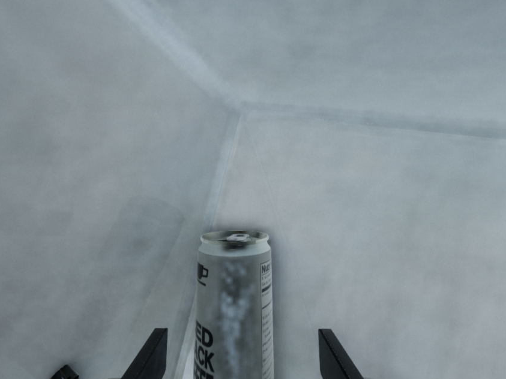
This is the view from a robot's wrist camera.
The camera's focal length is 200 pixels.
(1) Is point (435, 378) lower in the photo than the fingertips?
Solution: Yes
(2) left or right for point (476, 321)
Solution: Right
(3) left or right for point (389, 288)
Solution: Right
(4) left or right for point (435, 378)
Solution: Right
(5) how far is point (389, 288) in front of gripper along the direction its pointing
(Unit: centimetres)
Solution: Approx. 3.1 centimetres
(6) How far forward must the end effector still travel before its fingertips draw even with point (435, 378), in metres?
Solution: Approx. 0.023 metres
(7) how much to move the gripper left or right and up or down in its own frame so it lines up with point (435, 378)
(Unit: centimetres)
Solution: Right by 12.7 centimetres, then down by 3.9 centimetres
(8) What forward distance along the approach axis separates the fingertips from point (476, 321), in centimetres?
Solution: Approx. 1.5 centimetres
